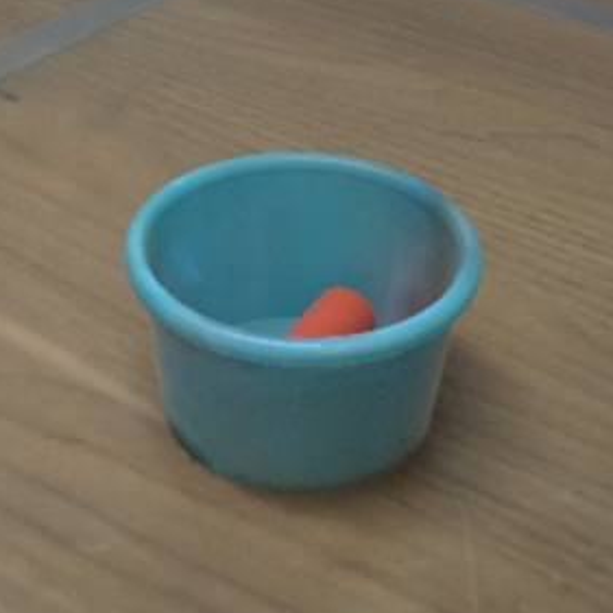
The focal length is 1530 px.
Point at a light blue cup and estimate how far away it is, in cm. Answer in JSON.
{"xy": [217, 284], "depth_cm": 35.4}
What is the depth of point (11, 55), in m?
0.482
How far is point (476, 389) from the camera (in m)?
0.349
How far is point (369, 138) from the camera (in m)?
0.442
